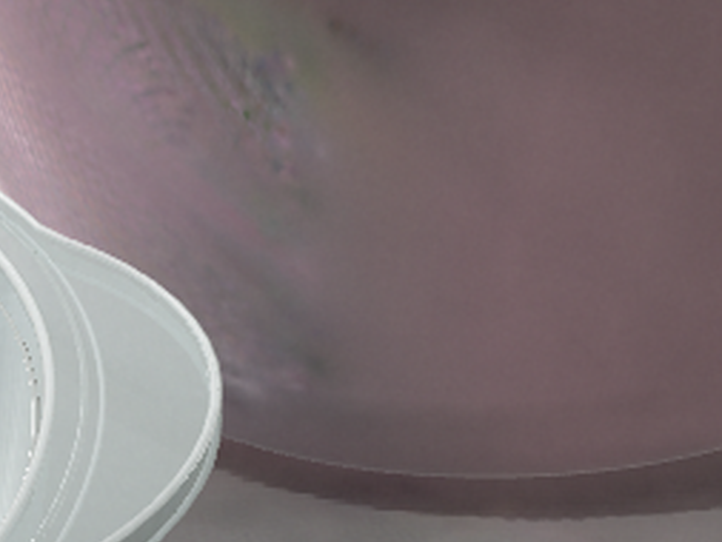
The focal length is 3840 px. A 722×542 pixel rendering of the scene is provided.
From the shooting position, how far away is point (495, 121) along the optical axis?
67.7cm

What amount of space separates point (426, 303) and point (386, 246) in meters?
0.01

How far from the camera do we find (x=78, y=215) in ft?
2.39

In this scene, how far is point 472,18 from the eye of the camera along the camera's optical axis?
665 millimetres

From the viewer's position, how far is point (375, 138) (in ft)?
2.24

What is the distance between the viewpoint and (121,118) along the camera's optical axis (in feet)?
2.31

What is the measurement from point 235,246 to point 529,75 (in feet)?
0.23

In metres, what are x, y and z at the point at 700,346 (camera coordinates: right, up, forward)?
(0.063, -0.014, 0.714)

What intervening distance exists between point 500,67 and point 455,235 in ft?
0.12

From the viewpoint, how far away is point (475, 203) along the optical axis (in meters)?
0.69

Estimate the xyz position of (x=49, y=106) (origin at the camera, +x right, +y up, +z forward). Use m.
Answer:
(-0.058, 0.031, 0.716)

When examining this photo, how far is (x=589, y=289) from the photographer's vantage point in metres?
0.70

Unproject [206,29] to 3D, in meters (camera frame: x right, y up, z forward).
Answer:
(-0.027, 0.043, 0.679)

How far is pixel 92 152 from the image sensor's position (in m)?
0.71

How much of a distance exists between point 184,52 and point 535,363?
0.290ft

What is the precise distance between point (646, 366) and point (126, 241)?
0.10 metres

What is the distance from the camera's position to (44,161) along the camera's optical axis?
0.73 metres
